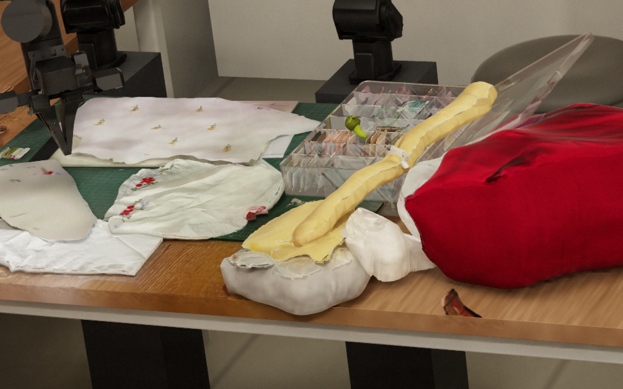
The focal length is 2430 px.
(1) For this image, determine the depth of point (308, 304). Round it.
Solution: 2.9 metres
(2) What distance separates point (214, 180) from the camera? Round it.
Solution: 3.3 metres
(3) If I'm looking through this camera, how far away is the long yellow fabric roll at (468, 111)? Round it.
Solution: 3.2 metres
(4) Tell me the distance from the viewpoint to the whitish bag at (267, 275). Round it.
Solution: 2.9 metres
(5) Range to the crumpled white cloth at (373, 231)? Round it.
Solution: 2.9 metres
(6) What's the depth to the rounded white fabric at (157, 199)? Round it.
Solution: 3.2 metres
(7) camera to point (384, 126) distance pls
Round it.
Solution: 3.3 metres
